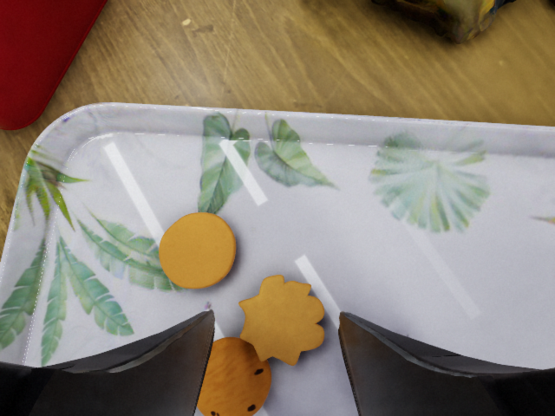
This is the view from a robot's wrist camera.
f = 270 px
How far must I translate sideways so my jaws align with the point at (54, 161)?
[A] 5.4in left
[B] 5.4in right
[A]

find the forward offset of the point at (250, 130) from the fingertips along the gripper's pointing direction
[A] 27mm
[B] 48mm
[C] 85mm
[C]

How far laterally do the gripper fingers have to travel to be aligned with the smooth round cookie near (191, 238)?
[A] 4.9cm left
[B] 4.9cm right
[A]

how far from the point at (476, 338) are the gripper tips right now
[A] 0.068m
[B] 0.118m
[B]

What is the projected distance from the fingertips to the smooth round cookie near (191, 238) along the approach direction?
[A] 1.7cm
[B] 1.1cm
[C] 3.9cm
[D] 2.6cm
[C]

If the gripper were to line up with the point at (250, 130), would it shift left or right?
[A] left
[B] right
[A]

